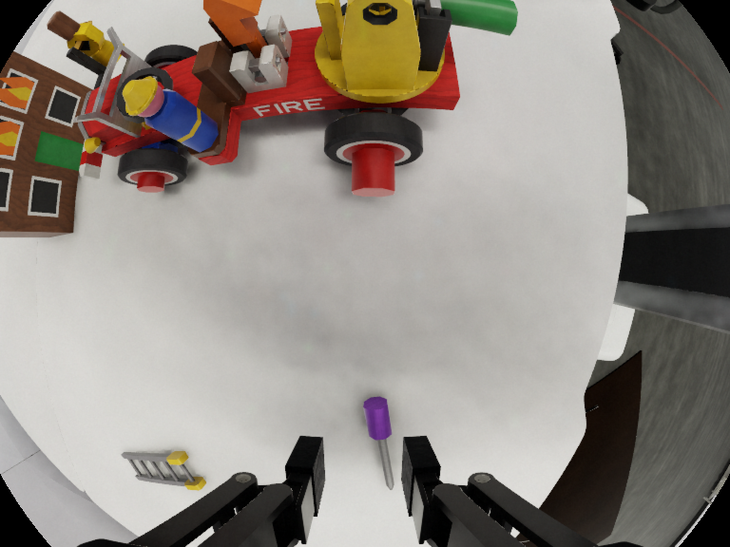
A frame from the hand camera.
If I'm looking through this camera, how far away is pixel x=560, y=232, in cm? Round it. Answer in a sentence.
From the viewpoint of this photo, pixel x=560, y=232 is 15 centimetres away.
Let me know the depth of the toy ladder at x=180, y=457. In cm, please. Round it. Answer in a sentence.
The estimated depth of the toy ladder at x=180, y=457 from the camera is 17 centimetres.
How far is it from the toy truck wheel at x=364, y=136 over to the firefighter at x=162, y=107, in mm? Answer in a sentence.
Measured point to point, the toy truck wheel at x=364, y=136 and the firefighter at x=162, y=107 are 81 millimetres apart.
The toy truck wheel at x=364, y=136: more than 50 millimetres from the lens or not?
yes
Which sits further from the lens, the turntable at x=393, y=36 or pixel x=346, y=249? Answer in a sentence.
Measured from the camera, the farther of pixel x=346, y=249 and the turntable at x=393, y=36 is pixel x=346, y=249.
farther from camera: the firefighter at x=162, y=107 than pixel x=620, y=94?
no
